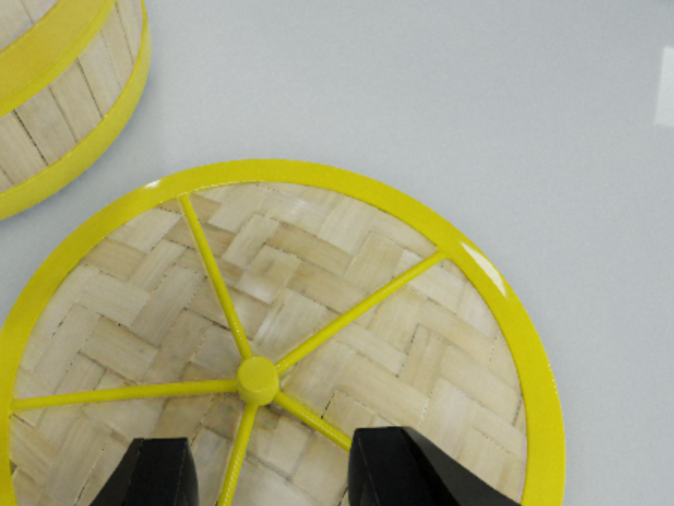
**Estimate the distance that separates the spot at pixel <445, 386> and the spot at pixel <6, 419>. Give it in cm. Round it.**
16 cm.

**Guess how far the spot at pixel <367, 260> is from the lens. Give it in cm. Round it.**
21 cm.

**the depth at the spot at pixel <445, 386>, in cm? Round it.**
19 cm.

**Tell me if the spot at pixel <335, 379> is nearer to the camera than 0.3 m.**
Yes.

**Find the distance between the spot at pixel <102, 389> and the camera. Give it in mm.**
166 mm.

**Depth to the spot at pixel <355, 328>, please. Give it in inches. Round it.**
7 in.

